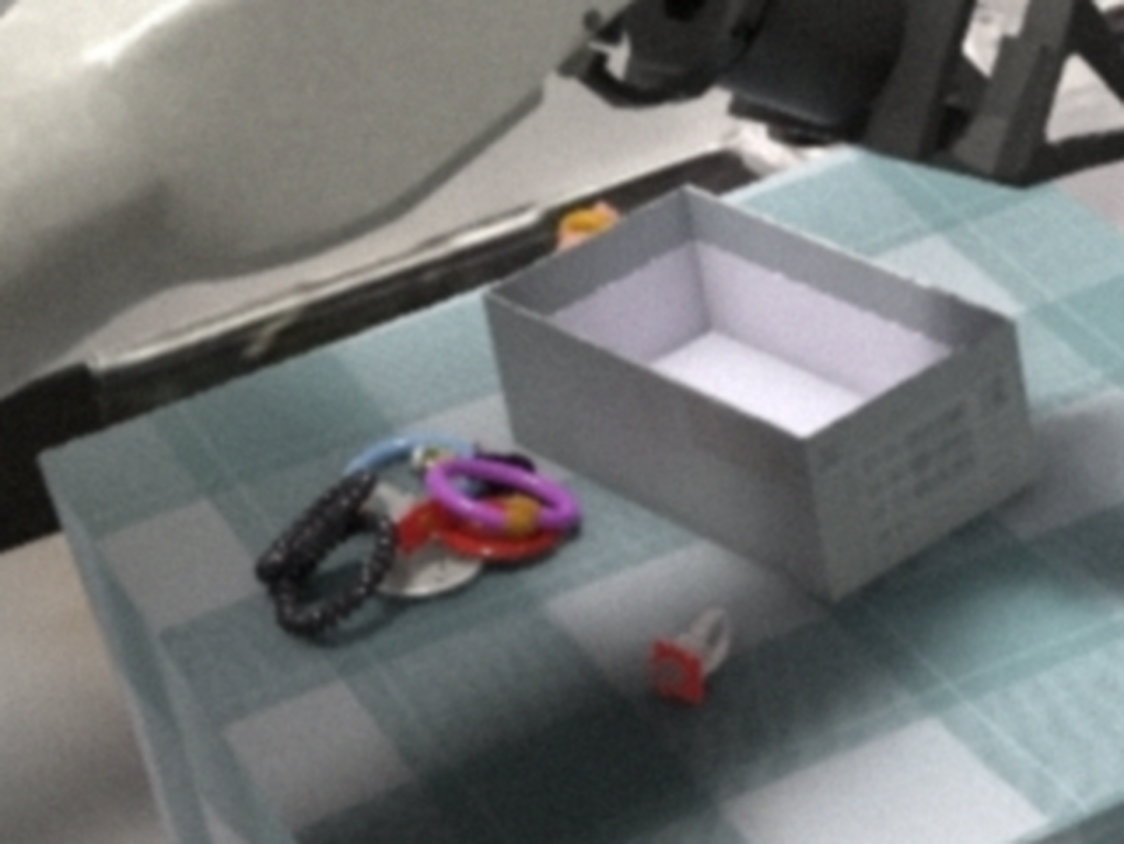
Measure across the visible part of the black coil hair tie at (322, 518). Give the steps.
True size: about 5.5 cm
Opposite edges: (261, 580), (372, 469)
Size in the image = sqrt((372 - 261)^2 + (580 - 469)^2) = 157 px
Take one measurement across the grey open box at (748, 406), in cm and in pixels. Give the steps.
True size: about 12.0 cm
Opposite edges: (688, 528), (829, 245)
Size in the image = sqrt((829 - 688)^2 + (528 - 245)^2) = 316 px
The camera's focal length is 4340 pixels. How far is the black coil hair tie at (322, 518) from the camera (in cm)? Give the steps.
Depth = focal length * true size / size in the image = 4340 * 5.5 / 157 = 152.0 cm
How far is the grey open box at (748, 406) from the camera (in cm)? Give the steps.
Depth = focal length * true size / size in the image = 4340 * 12.0 / 316 = 164.8 cm
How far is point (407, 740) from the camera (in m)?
1.445
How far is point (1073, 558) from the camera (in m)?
1.493
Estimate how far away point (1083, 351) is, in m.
1.624
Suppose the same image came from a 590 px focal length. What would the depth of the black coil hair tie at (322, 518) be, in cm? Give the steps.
Depth = focal length * true size / size in the image = 590 * 5.5 / 157 = 20.7 cm
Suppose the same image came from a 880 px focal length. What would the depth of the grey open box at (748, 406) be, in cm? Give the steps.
Depth = focal length * true size / size in the image = 880 * 12.0 / 316 = 33.4 cm
